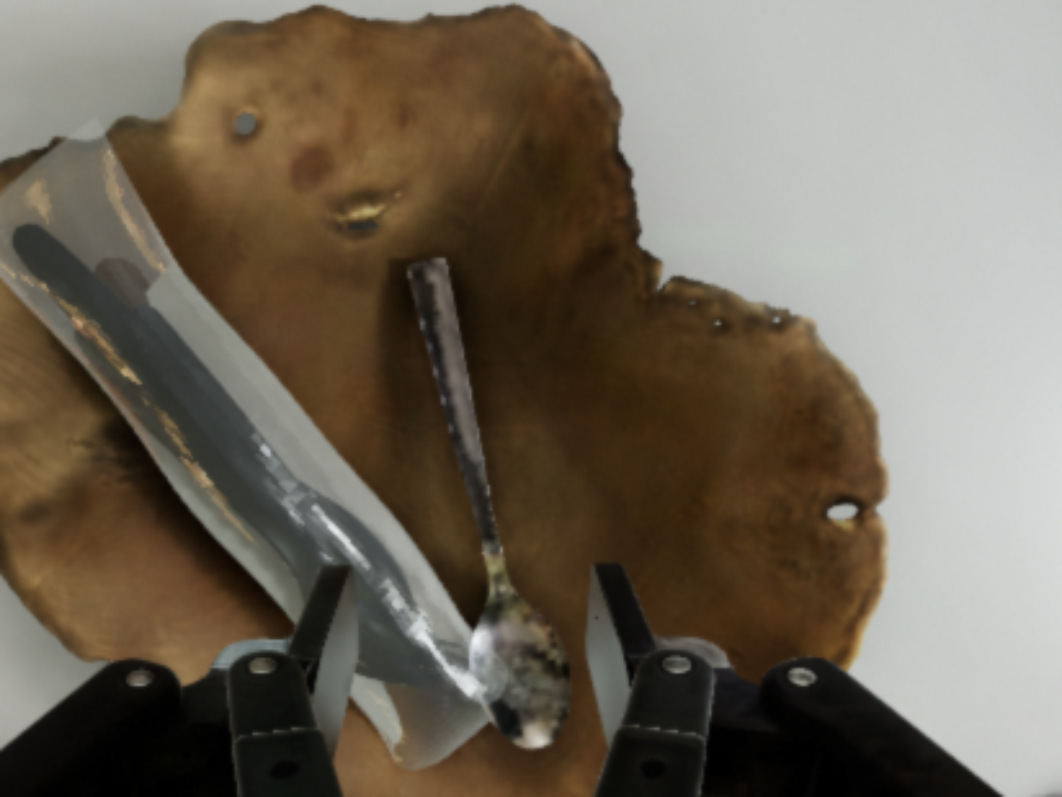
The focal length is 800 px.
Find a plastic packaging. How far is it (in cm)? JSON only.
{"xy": [114, 326], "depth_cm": 18.8}
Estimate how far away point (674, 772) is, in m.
0.083
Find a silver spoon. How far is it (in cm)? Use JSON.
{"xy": [540, 720], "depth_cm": 25.4}
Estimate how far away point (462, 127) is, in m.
0.224
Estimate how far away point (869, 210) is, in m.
0.284
